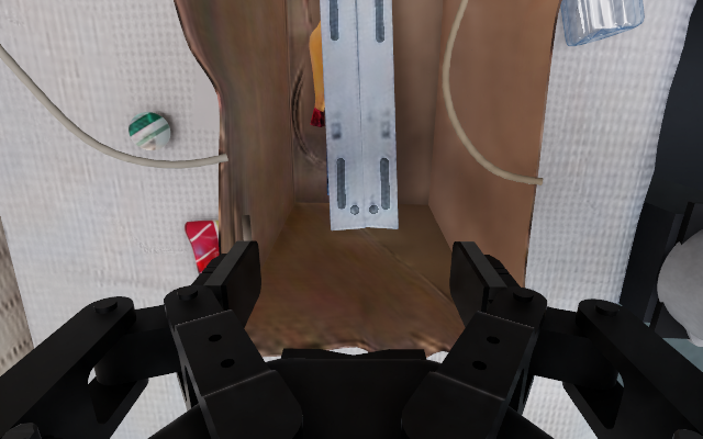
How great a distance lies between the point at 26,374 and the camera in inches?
3.10

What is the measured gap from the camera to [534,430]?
0.067 m

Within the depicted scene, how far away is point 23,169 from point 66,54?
137 millimetres

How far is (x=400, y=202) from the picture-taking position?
45.0 cm

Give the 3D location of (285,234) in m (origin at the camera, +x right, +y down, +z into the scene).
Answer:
(-0.059, 0.013, 0.360)

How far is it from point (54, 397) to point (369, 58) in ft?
1.091

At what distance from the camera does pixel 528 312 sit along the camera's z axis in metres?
0.099

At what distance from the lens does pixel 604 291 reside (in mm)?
483

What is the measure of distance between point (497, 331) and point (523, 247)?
114mm

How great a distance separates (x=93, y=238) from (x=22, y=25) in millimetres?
225

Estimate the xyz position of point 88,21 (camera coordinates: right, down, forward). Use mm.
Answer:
(-257, -194, 395)

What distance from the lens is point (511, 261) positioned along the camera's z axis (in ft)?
0.668

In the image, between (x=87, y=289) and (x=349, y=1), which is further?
(x=87, y=289)

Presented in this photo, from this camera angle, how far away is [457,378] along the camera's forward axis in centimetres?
7.0

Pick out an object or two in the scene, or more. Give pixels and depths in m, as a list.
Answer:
- silver folding laptop stand (353, 91): 0.352 m

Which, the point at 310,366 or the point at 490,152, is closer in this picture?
the point at 310,366

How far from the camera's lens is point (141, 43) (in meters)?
0.401

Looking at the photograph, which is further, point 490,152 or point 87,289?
point 87,289
